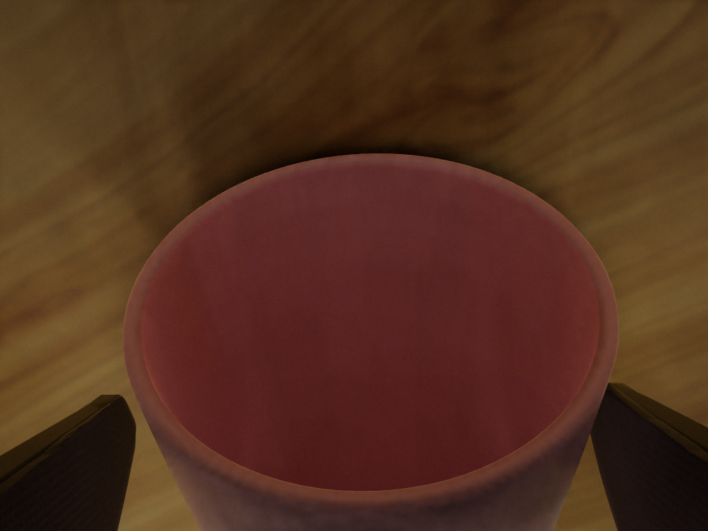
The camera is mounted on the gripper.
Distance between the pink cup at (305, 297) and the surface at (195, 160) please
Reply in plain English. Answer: My estimate is 38mm.
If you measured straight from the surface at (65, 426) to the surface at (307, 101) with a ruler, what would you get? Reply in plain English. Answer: 74mm
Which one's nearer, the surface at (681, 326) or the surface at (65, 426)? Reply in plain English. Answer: Looks like the surface at (65, 426).
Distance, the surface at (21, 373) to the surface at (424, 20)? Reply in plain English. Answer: roughly 127mm
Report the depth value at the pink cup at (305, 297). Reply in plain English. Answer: Estimated at 177mm.
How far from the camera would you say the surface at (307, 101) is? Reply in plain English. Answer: It's 158mm away.
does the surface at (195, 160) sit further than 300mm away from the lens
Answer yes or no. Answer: no
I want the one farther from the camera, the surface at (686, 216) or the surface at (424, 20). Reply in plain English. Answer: The surface at (686, 216) is further.
